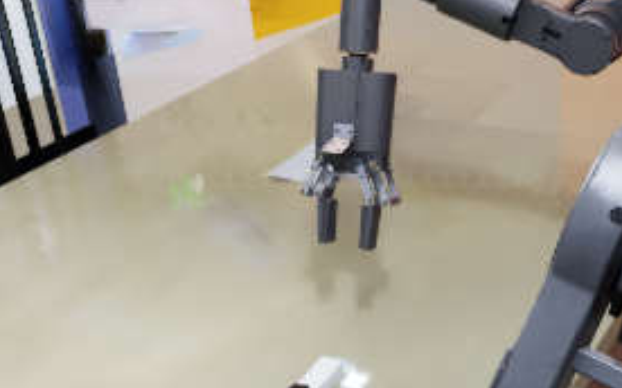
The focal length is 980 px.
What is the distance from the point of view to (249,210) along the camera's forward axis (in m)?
1.695

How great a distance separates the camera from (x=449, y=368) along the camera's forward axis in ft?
3.924

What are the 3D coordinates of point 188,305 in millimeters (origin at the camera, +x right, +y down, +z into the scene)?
(-176, 161, 1416)

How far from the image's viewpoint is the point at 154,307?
55.95 inches

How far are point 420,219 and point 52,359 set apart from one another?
24.16 inches

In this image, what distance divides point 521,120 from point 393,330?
79.8 centimetres

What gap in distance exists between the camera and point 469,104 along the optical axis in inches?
81.36

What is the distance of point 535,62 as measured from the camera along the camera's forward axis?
2288 millimetres

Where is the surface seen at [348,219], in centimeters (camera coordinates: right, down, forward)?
(6.2, 4.4, 161.9)

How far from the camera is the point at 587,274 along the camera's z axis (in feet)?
1.217

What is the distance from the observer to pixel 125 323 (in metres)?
1.389

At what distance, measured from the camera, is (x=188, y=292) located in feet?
4.768

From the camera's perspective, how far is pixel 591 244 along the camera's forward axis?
36.7 cm

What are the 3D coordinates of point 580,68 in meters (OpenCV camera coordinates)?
(0.307, -0.142, 1.115)
